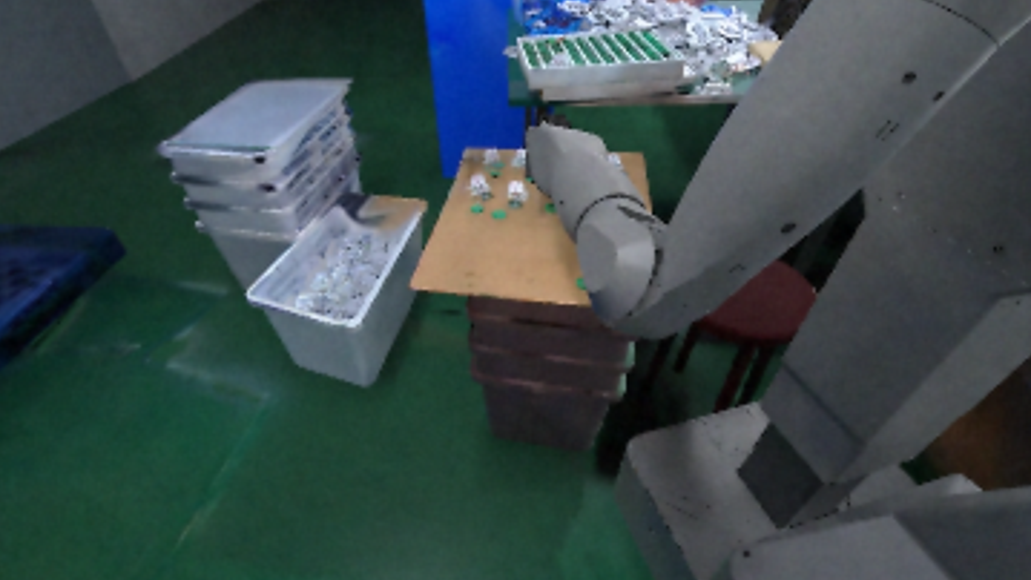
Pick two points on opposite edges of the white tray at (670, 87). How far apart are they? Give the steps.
Actual size ≈ 35.8 cm
Edge pixels: (540, 90), (694, 79)
Size in pixels = √((694 − 540)² + (90 − 79)²) = 154 px
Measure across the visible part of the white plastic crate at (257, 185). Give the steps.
Actual size ≈ 66.6 cm
Edge pixels: (195, 223), (353, 112)
Size in pixels = √((353 − 195)² + (223 − 112)²) = 193 px
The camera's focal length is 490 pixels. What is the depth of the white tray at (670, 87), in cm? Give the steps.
Depth = focal length × actual size / size in pixels = 490 × 35.8 / 154 = 113.9 cm
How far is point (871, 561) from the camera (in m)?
0.67
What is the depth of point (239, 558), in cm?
114.1
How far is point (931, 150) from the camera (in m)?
0.50
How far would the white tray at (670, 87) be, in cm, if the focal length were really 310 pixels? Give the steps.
Depth = focal length × actual size / size in pixels = 310 × 35.8 / 154 = 72.1 cm
